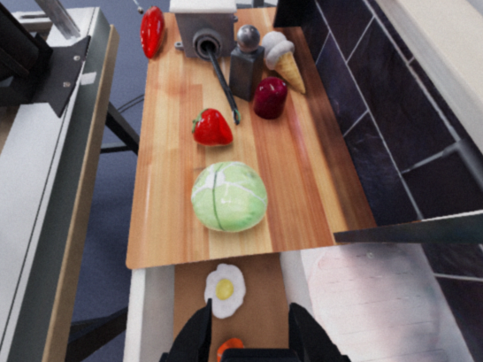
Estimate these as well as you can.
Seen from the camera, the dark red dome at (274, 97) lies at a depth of 207 mm.
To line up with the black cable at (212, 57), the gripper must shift left.
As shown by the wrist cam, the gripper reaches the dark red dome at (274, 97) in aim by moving up.
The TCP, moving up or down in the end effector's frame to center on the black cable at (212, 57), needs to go 255 mm up.
